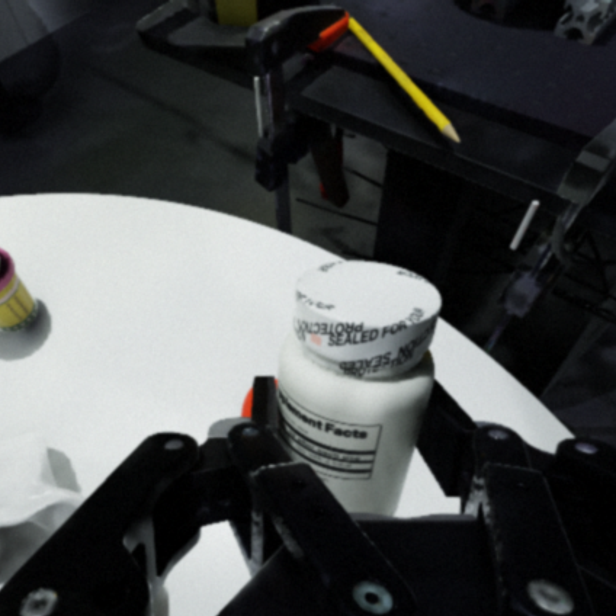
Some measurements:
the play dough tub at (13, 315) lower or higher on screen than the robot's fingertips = higher
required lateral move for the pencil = right
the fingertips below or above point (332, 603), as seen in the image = above
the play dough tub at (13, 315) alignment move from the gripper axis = 21.8 cm to the left, 2.9 cm down
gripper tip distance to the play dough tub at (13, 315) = 30.6 cm
